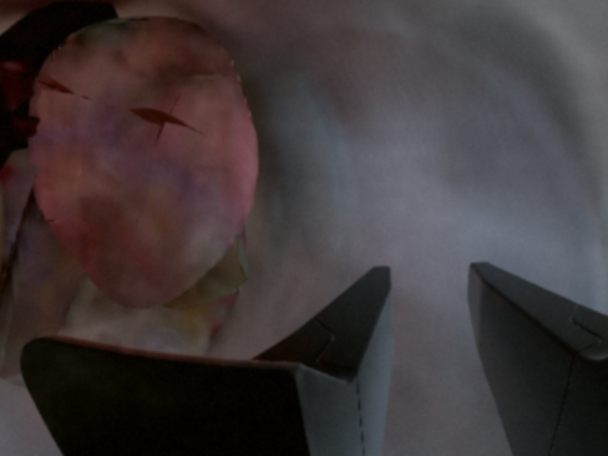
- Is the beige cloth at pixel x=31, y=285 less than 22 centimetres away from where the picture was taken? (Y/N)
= Y.
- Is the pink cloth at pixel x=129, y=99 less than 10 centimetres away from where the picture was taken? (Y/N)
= N.
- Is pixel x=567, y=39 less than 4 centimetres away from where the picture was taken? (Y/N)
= N.
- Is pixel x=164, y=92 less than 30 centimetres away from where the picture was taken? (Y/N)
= Y.
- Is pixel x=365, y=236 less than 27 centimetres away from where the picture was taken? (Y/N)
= Y.
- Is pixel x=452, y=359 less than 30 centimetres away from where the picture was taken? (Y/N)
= Y.
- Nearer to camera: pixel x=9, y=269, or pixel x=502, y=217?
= pixel x=502, y=217
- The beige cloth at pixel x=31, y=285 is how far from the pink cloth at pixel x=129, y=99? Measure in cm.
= 9.4
